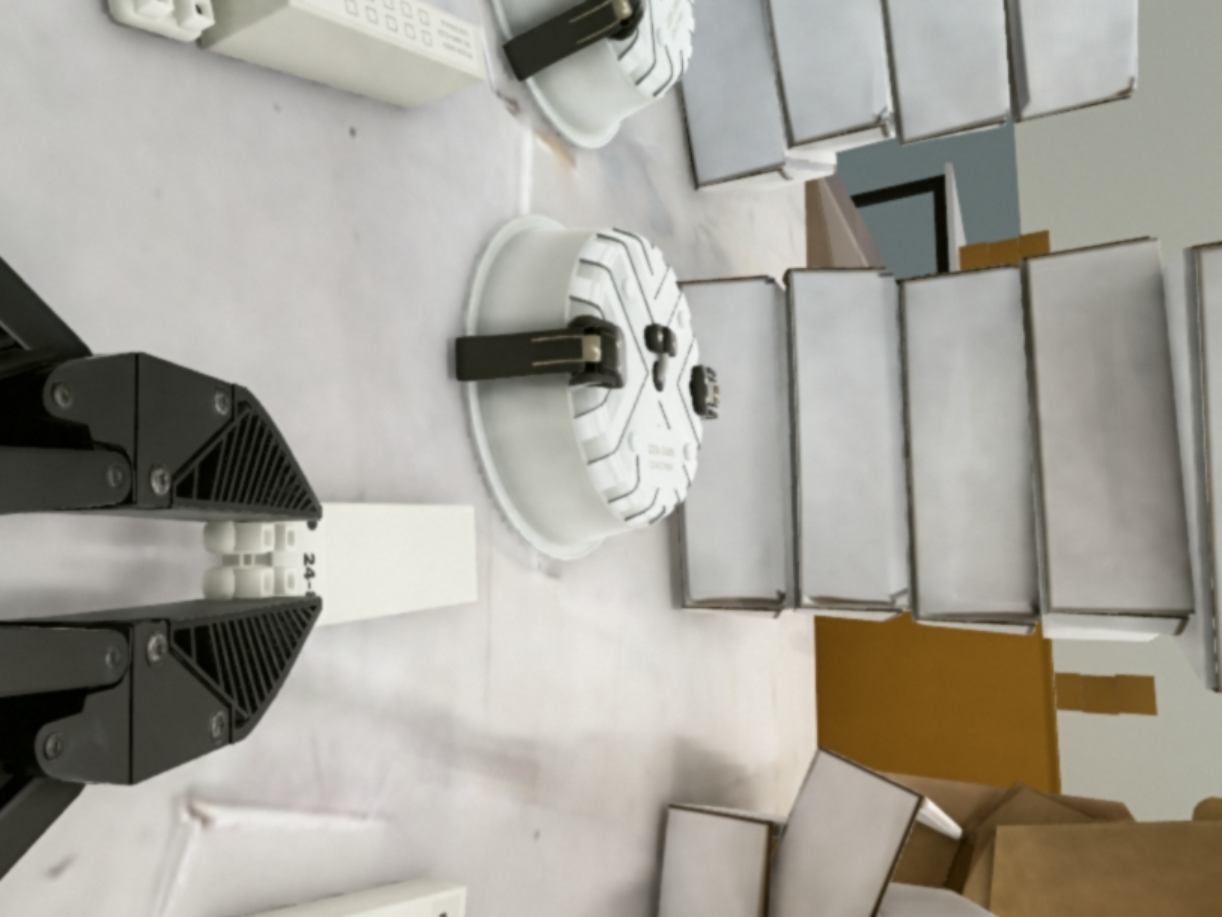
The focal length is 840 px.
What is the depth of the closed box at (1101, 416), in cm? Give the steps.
Real size: about 21.3 cm
Endpoints: (1087, 247), (1120, 639)
Apparent size = sqrt((1120 - 1087)^2 + (639 - 247)^2) = 393 px
Depth = focal length * real size / apparent size = 840 * 21.3 / 393 = 45.5 cm
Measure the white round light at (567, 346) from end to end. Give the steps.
Real size: about 14.9 cm
Endpoints: (514, 217), (642, 528)
Apparent size = sqrt((642 - 514)^2 + (528 - 217)^2) = 336 px
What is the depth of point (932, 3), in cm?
49.6
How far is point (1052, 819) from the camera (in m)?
0.543
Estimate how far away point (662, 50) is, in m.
0.402
